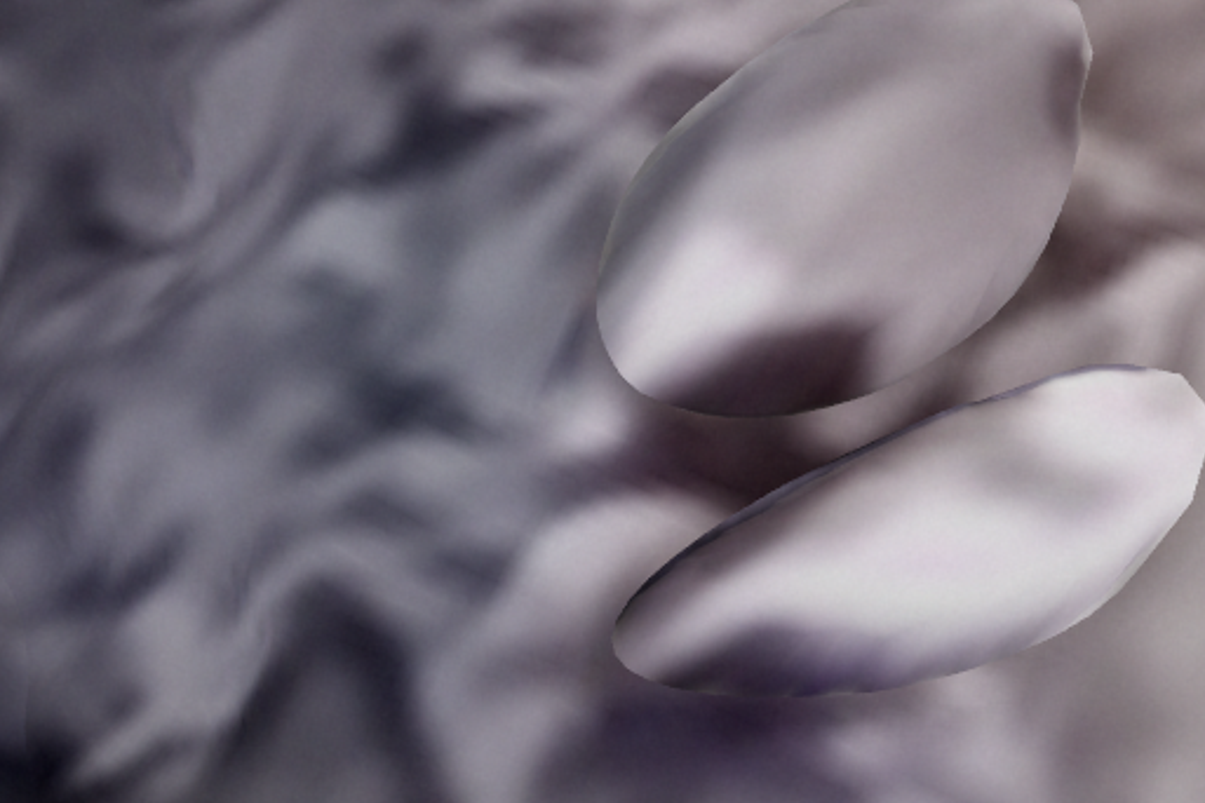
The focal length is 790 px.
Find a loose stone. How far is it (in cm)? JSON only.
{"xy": [846, 559], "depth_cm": 6.8}
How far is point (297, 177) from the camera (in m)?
0.106
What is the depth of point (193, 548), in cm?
10.3
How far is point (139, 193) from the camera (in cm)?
12.7
